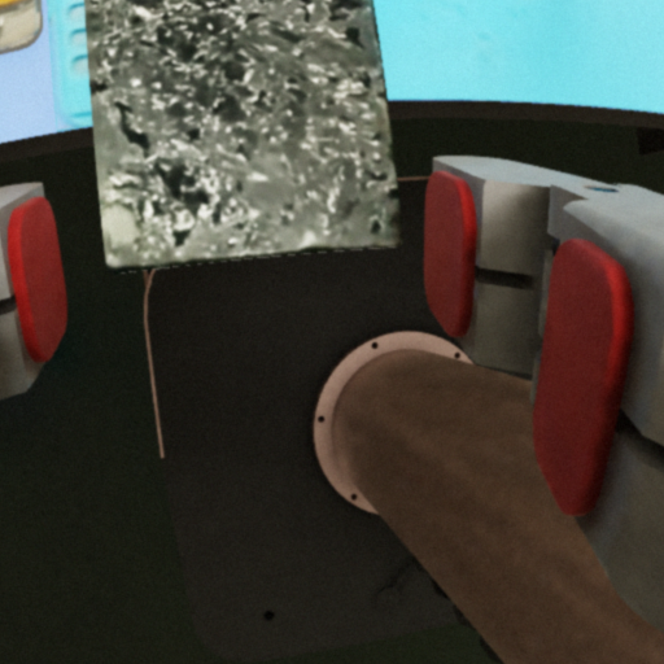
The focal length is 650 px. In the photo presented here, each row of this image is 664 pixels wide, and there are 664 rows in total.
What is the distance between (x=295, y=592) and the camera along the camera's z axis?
650mm

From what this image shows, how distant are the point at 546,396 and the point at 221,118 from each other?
9.8 cm

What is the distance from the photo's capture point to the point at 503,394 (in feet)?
1.30

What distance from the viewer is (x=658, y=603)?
2.32 inches

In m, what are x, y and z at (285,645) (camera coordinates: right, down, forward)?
(-0.045, 0.340, 0.652)

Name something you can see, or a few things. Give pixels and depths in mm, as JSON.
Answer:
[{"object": "shattered phone screen", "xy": [258, 161], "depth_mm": 145}]

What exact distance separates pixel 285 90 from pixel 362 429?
41.2cm

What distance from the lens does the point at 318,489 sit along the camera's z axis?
647 mm

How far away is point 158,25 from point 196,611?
619 millimetres

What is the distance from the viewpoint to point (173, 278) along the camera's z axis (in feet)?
1.97

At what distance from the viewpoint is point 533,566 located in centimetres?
25.8

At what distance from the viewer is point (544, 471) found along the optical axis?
8.1 cm

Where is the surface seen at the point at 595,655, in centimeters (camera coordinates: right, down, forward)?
(9.9, 11.2, 20.2)

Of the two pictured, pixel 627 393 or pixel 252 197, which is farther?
pixel 252 197

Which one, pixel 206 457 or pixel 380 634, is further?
pixel 380 634

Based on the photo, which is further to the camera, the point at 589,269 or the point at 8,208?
the point at 8,208

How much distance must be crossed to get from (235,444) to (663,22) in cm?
53.7

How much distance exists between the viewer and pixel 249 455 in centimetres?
62.9
